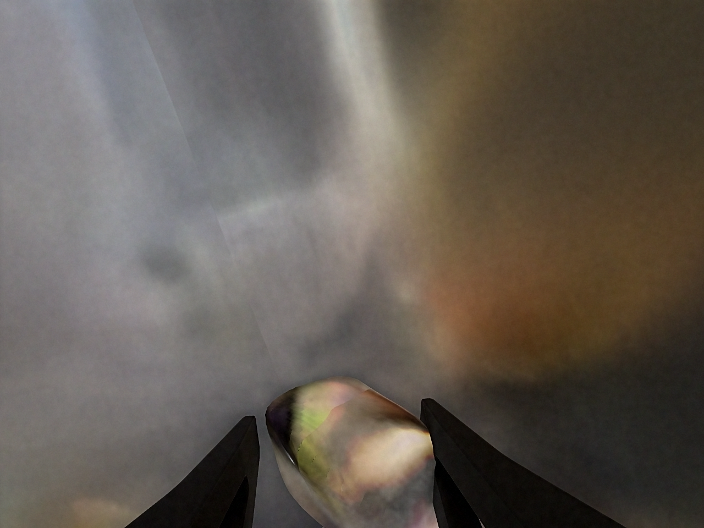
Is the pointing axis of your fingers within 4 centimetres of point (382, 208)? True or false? false
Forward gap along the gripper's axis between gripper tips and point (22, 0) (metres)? About 0.010 metres.
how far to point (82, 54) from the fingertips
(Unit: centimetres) About 10.9 centimetres.
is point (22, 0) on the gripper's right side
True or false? false
